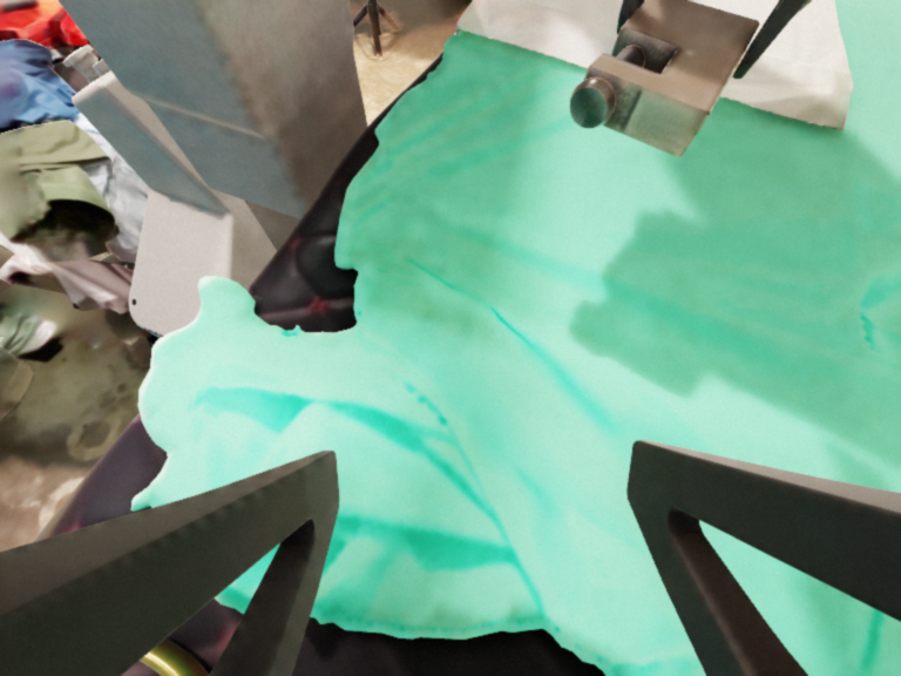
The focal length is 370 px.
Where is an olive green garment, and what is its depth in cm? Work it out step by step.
Pixel: (80, 224)
Edges: (52, 122), (58, 261)
Size in pixels = √((58 − 52)² + (261 − 122)²) = 139 px
Actual size ≈ 23.8 cm
Depth = focal length × actual size ÷ size in pixels = 370 × 23.8 ÷ 139 = 63.4 cm
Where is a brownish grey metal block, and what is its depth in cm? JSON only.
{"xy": [685, 79], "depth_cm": 13.3}
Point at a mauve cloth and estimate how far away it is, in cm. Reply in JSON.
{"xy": [101, 291], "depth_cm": 72.5}
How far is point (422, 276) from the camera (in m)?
0.178
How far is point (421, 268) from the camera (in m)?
0.183
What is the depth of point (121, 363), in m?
0.973
